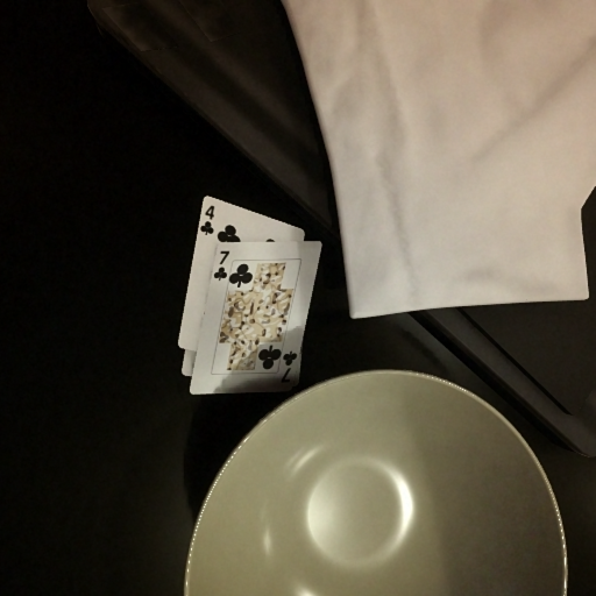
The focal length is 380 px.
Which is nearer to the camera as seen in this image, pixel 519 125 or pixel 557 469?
pixel 519 125

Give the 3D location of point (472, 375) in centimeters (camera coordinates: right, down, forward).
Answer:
(10.9, 4.9, 24.1)

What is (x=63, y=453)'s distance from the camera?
0.20m

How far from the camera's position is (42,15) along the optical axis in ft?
0.74

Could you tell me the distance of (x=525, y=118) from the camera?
192mm

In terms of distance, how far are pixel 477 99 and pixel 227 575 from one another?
0.26 m

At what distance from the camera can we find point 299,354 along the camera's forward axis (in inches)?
8.58

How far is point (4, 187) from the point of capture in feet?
0.69

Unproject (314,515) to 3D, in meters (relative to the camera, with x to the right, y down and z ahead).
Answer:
(0.009, 0.119, 0.211)

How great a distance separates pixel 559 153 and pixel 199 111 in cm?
18.9

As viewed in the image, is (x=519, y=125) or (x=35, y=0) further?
(x=35, y=0)

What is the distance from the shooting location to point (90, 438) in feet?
0.67

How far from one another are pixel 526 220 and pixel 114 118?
236 millimetres

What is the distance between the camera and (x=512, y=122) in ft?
0.63

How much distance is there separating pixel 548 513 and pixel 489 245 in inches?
5.07

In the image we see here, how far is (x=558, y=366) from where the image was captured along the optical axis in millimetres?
218

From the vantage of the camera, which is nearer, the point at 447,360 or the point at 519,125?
the point at 519,125
